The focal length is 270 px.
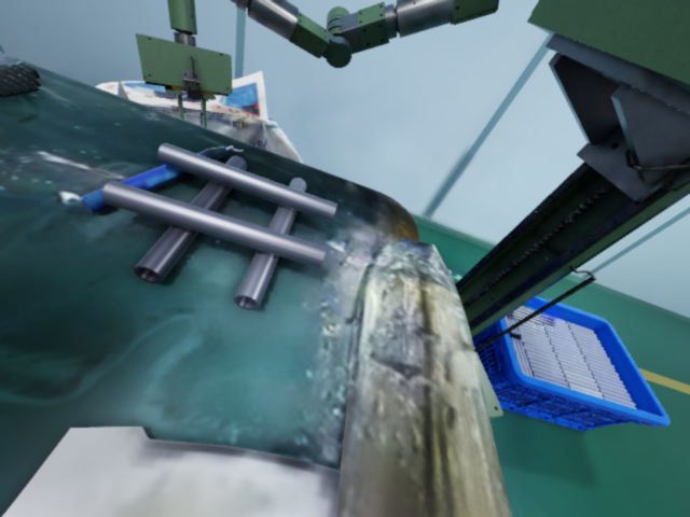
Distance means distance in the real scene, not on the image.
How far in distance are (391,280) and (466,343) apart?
72 mm

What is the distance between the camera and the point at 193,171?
0.211 metres

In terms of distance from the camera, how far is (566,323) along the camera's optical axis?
1205mm

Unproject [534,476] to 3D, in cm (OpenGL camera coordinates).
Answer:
(67.1, -77.5, -96.7)

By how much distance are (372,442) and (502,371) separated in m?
1.001

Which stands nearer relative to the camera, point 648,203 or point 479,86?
point 648,203

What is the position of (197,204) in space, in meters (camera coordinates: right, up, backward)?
(-0.107, 0.040, -0.198)

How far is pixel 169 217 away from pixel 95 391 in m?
0.099

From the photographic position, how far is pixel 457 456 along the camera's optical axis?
0.148 metres

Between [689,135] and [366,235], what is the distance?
451 millimetres

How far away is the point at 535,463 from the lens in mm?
999

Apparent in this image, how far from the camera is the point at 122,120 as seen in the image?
256mm

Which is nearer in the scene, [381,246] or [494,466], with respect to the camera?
[494,466]

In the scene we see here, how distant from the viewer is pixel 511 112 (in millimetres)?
1300

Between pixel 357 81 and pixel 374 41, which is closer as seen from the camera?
pixel 374 41

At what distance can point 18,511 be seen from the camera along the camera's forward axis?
9.6 cm

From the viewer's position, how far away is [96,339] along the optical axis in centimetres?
13.8
